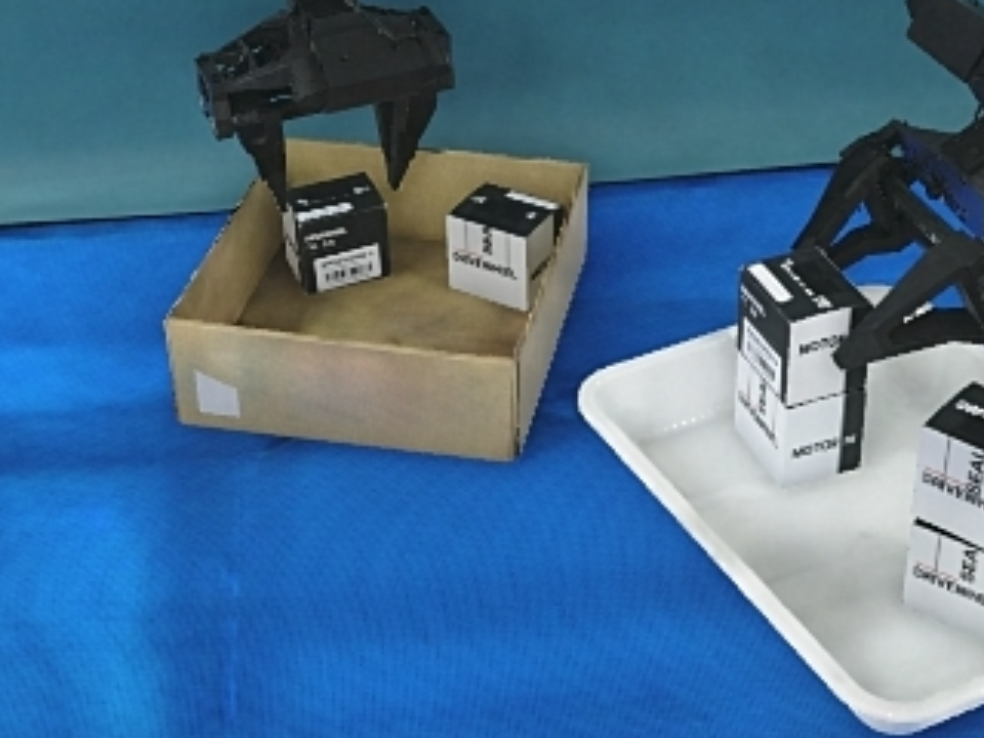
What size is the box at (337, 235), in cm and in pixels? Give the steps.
Real size: about 6.9 cm
Edges: (325, 181), (348, 285)
Size in the image = sqrt((348 - 325)^2 + (285 - 181)^2) = 107 px
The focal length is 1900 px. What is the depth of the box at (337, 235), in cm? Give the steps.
Depth = focal length * real size / size in the image = 1900 * 6.9 / 107 = 122.5 cm
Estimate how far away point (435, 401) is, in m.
1.06
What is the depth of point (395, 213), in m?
1.26
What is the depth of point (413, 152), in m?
1.18
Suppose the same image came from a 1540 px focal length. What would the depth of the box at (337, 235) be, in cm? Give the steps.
Depth = focal length * real size / size in the image = 1540 * 6.9 / 107 = 99.3 cm
